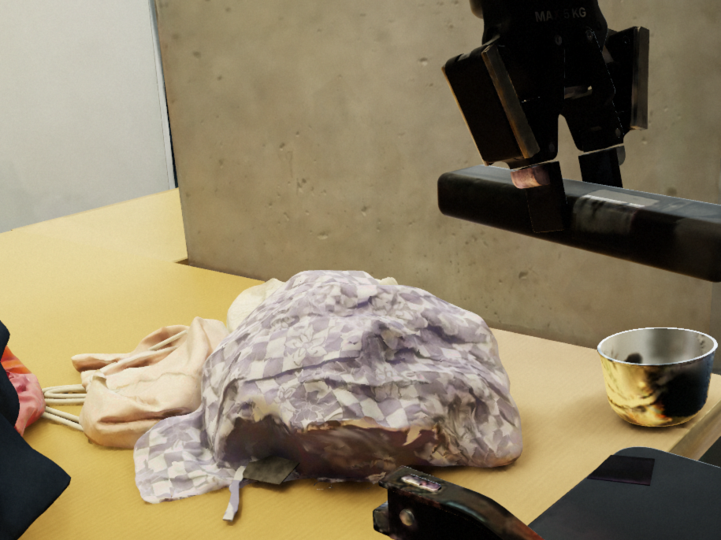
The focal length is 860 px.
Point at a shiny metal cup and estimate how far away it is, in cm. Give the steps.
Location: (667, 382)
Edges: (603, 377), (710, 377)
Size in the image = 710 - 603 = 107 px
Actual size: about 7.8 cm
Depth = focal length * actual size / size in the image = 860 * 7.8 / 107 = 62.7 cm
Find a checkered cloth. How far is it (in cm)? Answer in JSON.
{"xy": [351, 367], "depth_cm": 59.9}
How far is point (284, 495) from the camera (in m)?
0.618
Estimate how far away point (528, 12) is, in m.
0.453
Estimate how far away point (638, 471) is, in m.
0.434
